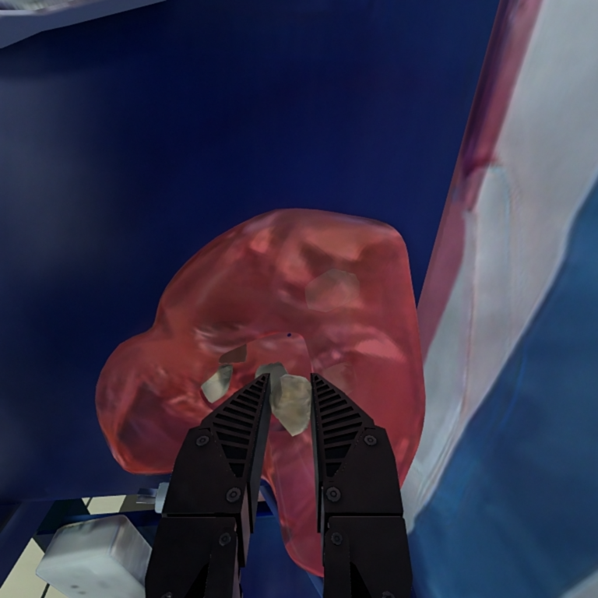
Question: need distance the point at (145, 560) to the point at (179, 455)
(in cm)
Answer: 35.2 cm

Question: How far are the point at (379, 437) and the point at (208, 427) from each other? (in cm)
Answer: 7.1 cm

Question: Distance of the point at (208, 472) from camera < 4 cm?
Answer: no

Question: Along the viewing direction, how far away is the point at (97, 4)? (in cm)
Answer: 10.6 cm

